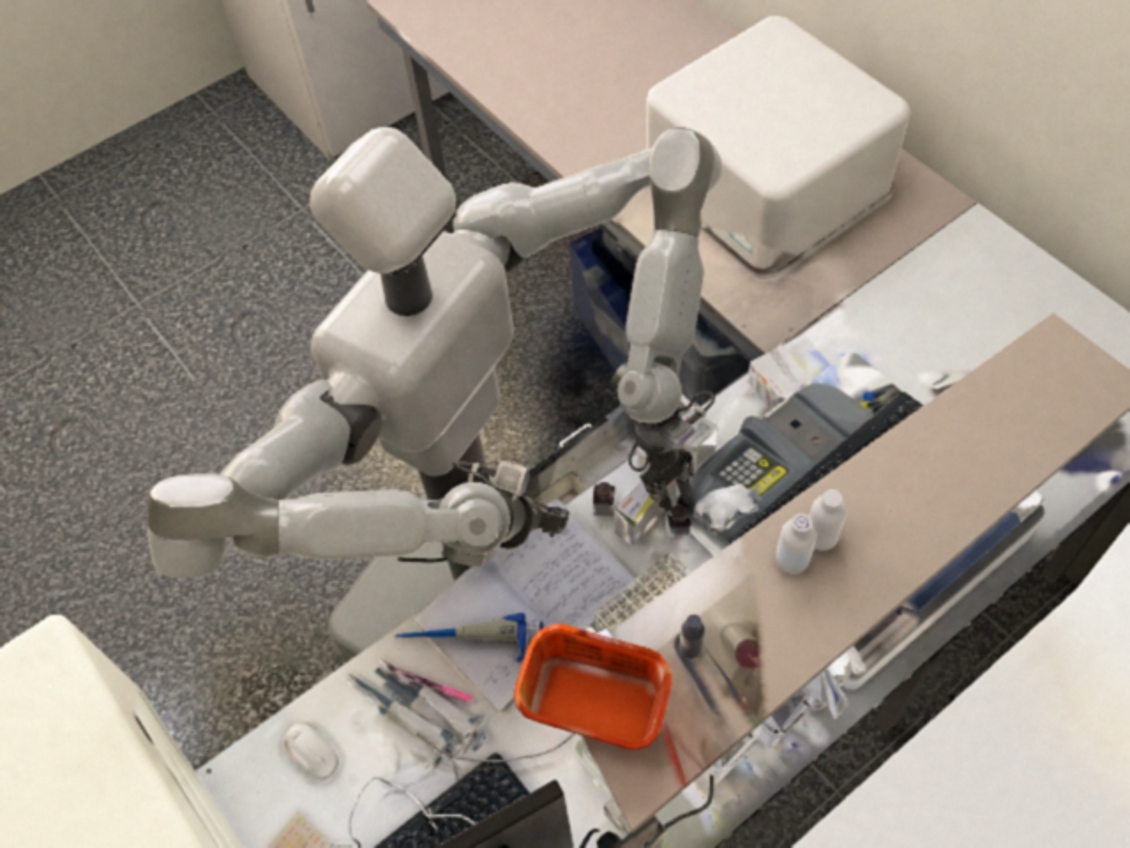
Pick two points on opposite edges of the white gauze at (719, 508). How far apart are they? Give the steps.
Physical size ≈ 10.1 cm
Edge pixels: (701, 520), (751, 489)
Size in the image = sqrt((751 - 701)^2 + (520 - 489)^2) = 59 px
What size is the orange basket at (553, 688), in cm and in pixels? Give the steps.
Physical size ≈ 18.5 cm
Edge pixels: (522, 665), (666, 707)
Size in the image = sqrt((666 - 522)^2 + (707 - 665)^2) = 150 px
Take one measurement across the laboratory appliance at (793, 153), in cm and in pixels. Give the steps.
Physical size ≈ 45.9 cm
Edge pixels: (720, 46), (846, 229)
Size in the image = sqrt((846 - 720)^2 + (229 - 46)^2) = 222 px
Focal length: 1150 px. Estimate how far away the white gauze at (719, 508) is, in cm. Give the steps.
Depth = focal length * physical size / size in the image = 1150 * 10.1 / 59 = 196.9 cm
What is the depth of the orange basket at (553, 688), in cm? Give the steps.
Depth = focal length * physical size / size in the image = 1150 * 18.5 / 150 = 141.8 cm
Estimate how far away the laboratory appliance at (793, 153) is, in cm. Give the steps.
Depth = focal length * physical size / size in the image = 1150 * 45.9 / 222 = 237.8 cm
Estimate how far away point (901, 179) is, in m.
2.471
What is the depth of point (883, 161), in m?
2.309
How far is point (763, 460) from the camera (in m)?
2.036
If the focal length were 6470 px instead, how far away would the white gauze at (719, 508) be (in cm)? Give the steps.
Depth = focal length * physical size / size in the image = 6470 * 10.1 / 59 = 1107.6 cm
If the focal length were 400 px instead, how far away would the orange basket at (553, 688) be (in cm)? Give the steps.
Depth = focal length * physical size / size in the image = 400 * 18.5 / 150 = 49.3 cm
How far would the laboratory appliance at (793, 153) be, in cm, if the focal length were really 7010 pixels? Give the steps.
Depth = focal length * physical size / size in the image = 7010 * 45.9 / 222 = 1449.4 cm
